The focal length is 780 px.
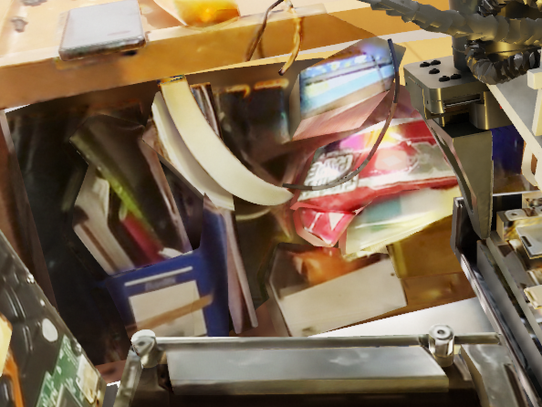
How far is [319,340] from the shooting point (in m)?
0.370

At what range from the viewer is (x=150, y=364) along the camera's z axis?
0.372 meters

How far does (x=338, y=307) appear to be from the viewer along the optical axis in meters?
0.954

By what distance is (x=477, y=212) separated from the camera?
1.416 feet

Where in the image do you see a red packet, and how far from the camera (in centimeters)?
[319,228], 91.7 centimeters

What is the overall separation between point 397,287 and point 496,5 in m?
0.610

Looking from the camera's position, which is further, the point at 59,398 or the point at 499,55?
the point at 499,55

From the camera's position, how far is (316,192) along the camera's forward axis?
0.905 metres

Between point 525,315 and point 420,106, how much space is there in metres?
0.122

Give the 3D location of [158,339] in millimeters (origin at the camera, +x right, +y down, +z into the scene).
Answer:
(-55, 66, 376)

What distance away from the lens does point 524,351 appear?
0.403 m

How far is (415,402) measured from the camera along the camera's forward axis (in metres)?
0.349

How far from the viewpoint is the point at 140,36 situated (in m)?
0.707

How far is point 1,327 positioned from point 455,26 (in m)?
0.211

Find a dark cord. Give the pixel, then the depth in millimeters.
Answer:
[393, 110], 799 millimeters

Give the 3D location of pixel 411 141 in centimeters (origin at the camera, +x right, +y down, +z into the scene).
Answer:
(16.0, -7.0, 88.4)

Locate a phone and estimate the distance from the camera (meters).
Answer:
(87,25), 0.760 meters

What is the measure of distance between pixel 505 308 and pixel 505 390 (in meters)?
0.087

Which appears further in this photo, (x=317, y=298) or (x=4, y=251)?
(x=317, y=298)

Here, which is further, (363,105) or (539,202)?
(363,105)
